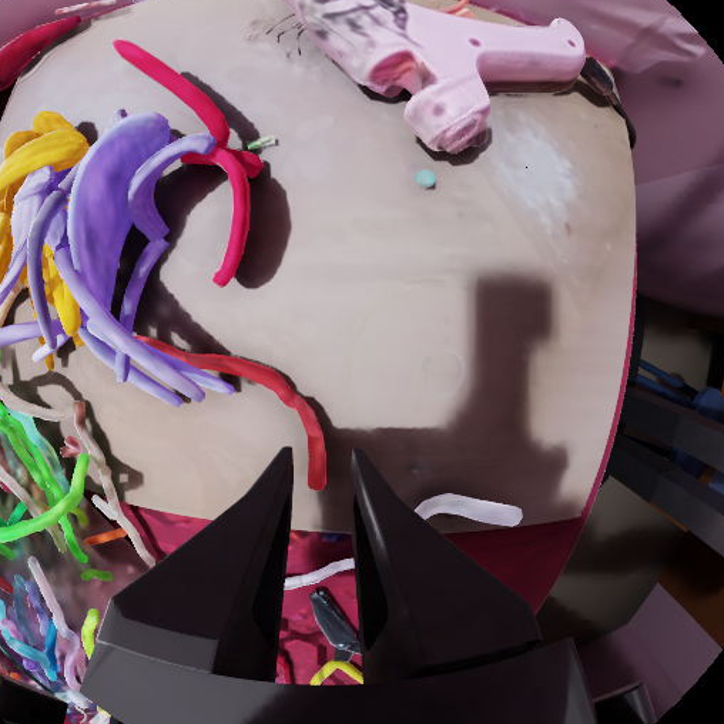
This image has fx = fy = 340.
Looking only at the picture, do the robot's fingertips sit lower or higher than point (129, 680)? In the picture, the robot's fingertips appear higher than point (129, 680).
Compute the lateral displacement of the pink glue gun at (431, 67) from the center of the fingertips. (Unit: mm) Should be 35 mm to the right.
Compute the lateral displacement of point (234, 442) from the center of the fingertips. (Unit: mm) Should be 35 mm to the left.
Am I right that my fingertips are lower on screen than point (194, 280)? Yes.
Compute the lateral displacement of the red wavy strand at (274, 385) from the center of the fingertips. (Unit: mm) Should be 17 mm to the left.
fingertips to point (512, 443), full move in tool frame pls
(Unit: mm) The gripper should go 82 mm to the right, 13 mm down and 16 mm forward.
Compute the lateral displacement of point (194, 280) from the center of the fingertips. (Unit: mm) Should be 47 mm to the left.
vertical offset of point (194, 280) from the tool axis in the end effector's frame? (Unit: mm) Shift 52 mm up.
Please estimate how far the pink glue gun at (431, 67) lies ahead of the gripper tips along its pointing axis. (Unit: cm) 2.9 cm from the fingertips.
